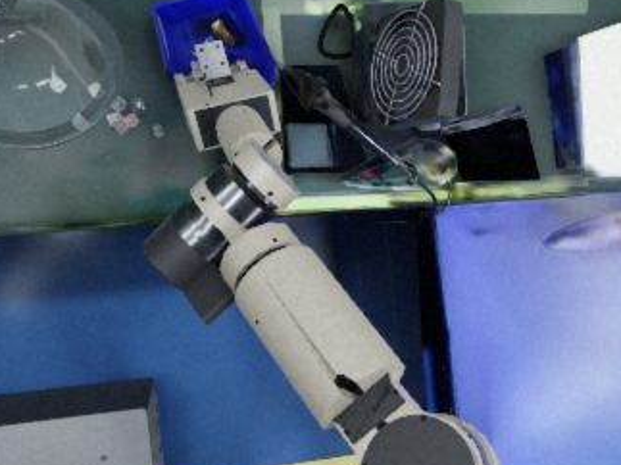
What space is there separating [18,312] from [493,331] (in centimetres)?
107.0

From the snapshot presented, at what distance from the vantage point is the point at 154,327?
1.51 metres

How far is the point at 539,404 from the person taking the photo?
91.9 centimetres

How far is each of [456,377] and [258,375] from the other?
0.75 m

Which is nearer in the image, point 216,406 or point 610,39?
point 610,39

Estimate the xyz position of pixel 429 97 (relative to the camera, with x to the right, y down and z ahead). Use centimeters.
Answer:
(12.5, -13.7, 67.2)

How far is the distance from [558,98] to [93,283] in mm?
1077

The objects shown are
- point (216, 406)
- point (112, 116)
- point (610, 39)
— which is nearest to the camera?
point (112, 116)

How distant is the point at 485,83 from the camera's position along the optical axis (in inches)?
34.65

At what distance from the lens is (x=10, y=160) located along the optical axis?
2.565 feet

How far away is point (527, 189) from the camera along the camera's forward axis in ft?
2.94

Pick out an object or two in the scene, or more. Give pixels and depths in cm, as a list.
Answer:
- soldering iron (329, 108): 77.4 cm
- clear cover (56, 50): 62.2 cm
- dark grey machine (391, 45): 74.2 cm

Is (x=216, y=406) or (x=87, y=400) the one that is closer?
(x=87, y=400)

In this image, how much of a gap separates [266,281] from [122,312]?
114.7 cm

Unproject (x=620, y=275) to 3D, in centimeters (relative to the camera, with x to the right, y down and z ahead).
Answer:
(48.0, 6.8, 95.0)

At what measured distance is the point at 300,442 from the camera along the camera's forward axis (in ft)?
5.18

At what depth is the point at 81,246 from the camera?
1.48m

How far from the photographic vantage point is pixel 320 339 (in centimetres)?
40.7
